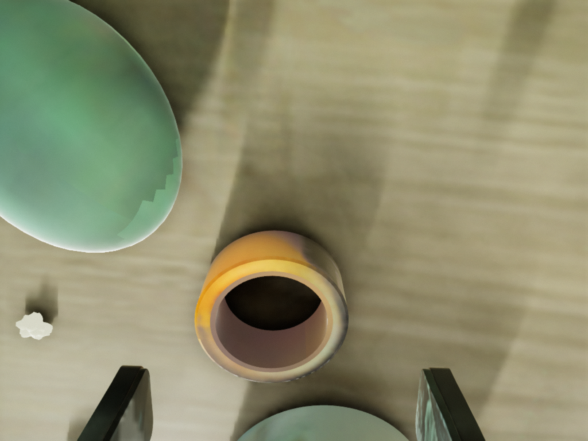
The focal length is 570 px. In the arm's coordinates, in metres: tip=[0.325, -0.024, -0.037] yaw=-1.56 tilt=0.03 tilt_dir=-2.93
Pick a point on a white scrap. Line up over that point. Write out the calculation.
White scrap: pixel (29, 321)
Going straight down, the gripper lands at: (285, 313)
Gap right in the picture ~ -0.088 m
Gap up in the picture ~ -0.001 m
Picture right, in the arm's axes = (cos(yaw), sin(yaw)) = (cos(-1.56), sin(-1.56)) = (0.011, -1.000)
Picture up, in the arm's axes = (-sin(yaw), cos(yaw)) = (1.000, 0.011)
Move = gap right * picture right + gap up * picture up = -0.088 * (0.011, -1.000) + (-0.001) * (1.000, 0.011) = (-0.002, 0.088) m
Target = tip + move = (0.325, -0.024) + (-0.002, 0.088) = (0.323, 0.064) m
Length of the move = sqrt((-0.002)**2 + 0.088**2) = 0.088 m
Lined up already (within 0.02 m)? 0.088 >= 0.02, so no
